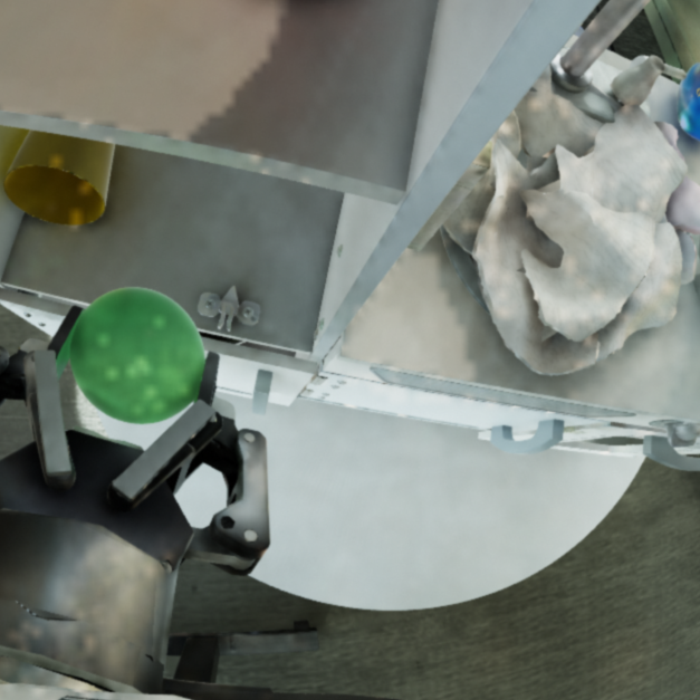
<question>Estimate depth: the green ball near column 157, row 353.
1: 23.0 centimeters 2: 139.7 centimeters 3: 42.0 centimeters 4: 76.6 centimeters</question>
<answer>1</answer>
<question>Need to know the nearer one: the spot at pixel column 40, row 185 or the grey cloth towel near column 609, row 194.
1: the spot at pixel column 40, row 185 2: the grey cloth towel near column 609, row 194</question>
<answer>2</answer>
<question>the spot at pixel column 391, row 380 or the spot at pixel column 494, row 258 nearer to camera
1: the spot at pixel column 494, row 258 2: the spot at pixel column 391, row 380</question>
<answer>1</answer>
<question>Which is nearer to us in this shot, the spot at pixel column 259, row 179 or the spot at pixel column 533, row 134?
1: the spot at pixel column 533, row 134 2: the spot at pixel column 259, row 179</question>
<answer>1</answer>
